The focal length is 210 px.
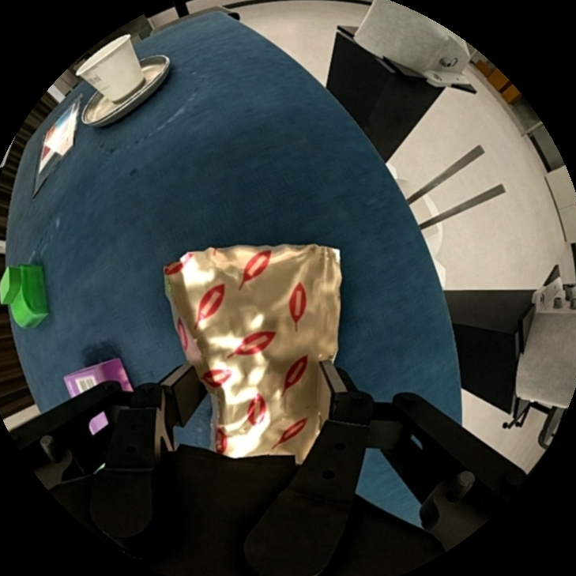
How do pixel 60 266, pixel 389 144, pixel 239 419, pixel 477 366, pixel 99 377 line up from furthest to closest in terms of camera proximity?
pixel 389 144 → pixel 477 366 → pixel 60 266 → pixel 99 377 → pixel 239 419

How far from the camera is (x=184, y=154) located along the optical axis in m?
0.141

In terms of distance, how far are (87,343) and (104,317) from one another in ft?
0.145

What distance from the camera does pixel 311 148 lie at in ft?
0.467

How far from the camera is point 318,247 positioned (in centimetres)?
10.3

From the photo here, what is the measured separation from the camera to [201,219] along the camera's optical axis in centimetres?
14.0

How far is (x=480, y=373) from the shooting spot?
0.218 m

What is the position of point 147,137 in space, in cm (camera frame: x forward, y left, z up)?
(14.1, 13.8, 15.1)

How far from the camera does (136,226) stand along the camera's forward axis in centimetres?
13.9

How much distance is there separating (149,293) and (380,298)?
0.561 ft

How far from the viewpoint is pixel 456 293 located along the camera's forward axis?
0.377 metres

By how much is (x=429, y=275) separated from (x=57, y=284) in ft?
1.212

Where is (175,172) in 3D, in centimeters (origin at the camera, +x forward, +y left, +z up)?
(14.0, 9.2, 9.5)

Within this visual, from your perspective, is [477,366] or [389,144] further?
[389,144]

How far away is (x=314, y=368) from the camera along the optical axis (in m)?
0.101

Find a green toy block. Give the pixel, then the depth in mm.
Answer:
[42, 306], 126 mm

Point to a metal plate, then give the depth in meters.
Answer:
[141,97], 0.128 meters

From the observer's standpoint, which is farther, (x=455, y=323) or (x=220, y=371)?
(x=455, y=323)

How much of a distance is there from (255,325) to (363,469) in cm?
18.5
